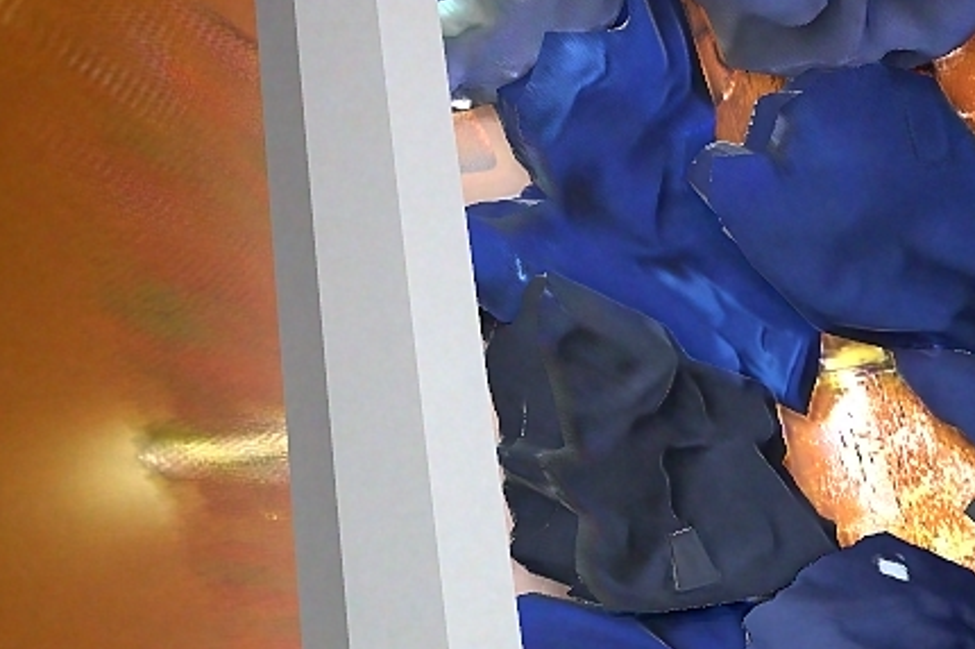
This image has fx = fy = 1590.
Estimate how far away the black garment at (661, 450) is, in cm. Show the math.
Real span ≈ 43.5 cm
Endpoints: (644, 315), (682, 608)
Span in pixels = √((682 - 644)² + (608 - 315)²) = 295 px
Distance = focal length · real span / span in pixels = 1590 · 43.5 / 295 = 234.5 cm
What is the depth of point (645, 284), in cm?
236.7
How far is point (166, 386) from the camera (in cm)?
251.3
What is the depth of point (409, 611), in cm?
96.7
